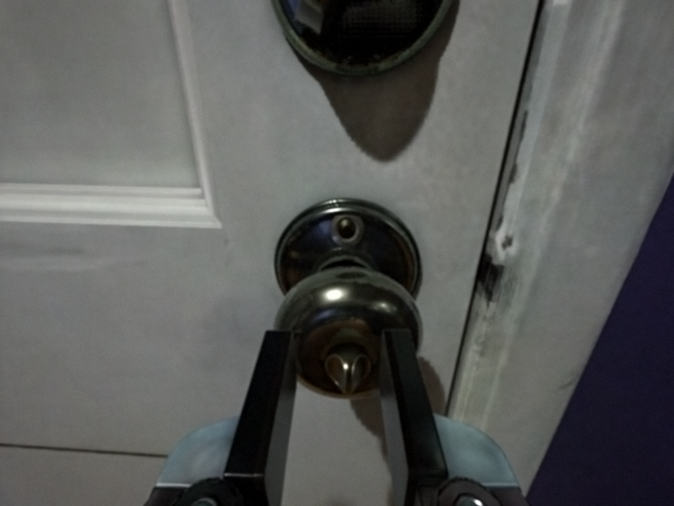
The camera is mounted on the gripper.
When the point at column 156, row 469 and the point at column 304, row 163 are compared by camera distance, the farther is the point at column 156, row 469.
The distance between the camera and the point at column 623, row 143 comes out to 0.110 m.
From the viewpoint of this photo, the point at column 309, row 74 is 0.123 m away.
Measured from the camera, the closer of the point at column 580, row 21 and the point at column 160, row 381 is the point at column 580, row 21.
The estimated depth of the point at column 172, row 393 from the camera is 0.206 m.
